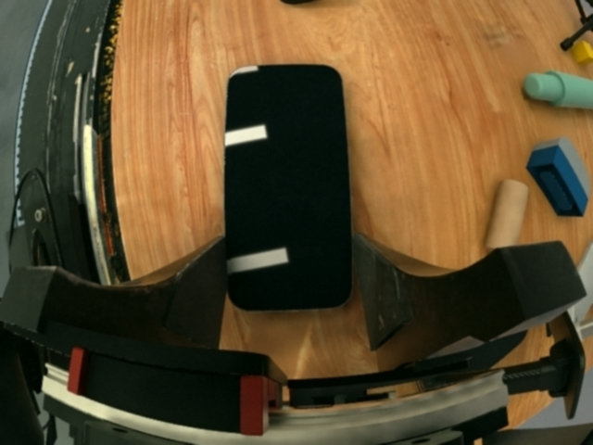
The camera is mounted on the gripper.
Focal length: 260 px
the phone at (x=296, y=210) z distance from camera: 14.1 centimeters
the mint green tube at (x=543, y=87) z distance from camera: 12.6 centimeters
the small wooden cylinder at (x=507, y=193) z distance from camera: 13.9 centimeters
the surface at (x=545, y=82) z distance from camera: 12.5 centimeters
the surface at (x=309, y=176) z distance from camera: 14.1 centimeters
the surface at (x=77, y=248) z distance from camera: 14.4 centimeters
